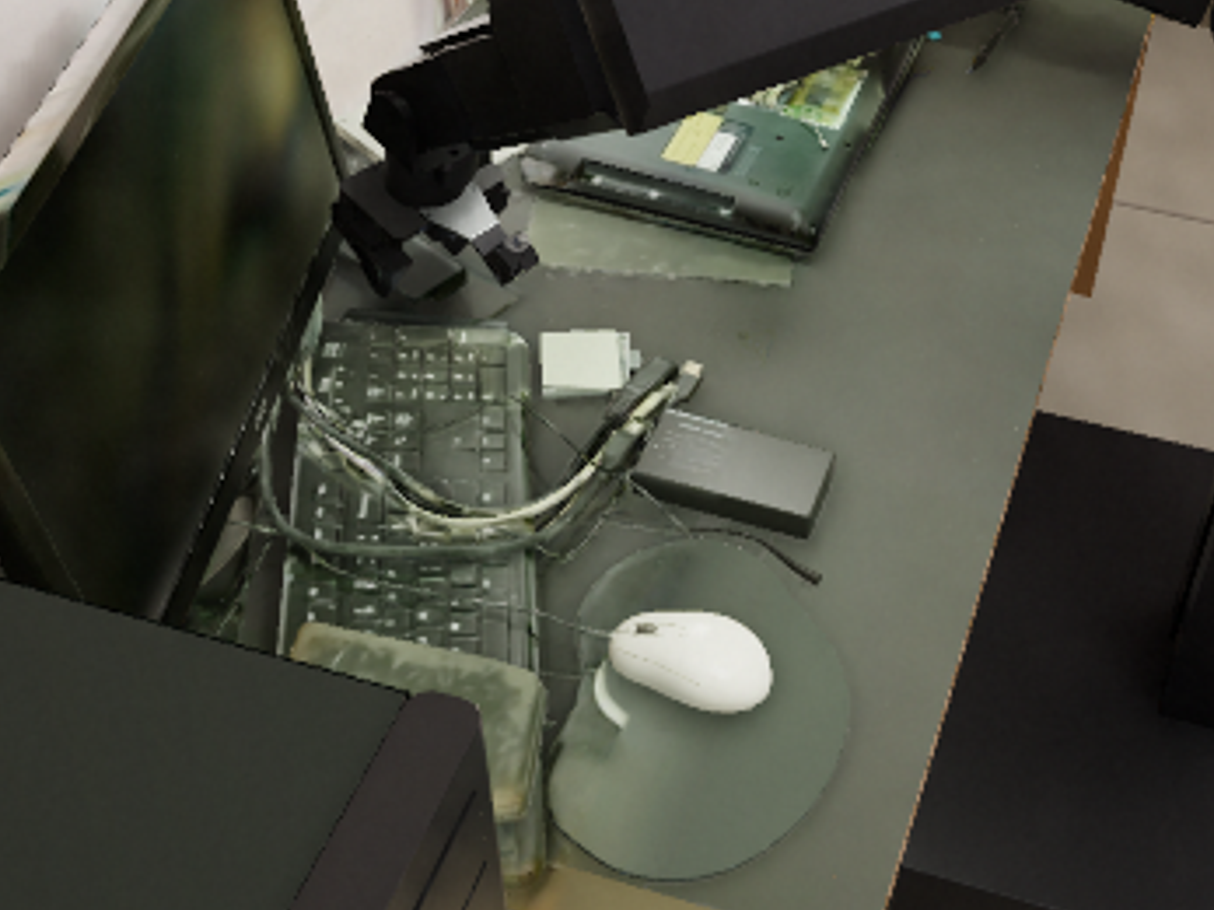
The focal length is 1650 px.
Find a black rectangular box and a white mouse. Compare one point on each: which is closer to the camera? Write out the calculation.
Black rectangular box: at (708, 456), depth: about 111.0 cm
White mouse: at (680, 652), depth: about 97.4 cm
Comparison: 97.4 < 111.0
Closer to the camera: white mouse
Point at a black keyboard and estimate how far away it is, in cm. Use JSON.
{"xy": [425, 372], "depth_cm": 115.6}
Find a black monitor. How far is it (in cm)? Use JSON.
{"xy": [159, 267], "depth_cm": 92.5}
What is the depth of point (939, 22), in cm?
83.7
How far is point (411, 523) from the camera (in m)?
1.051
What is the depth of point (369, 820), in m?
0.509
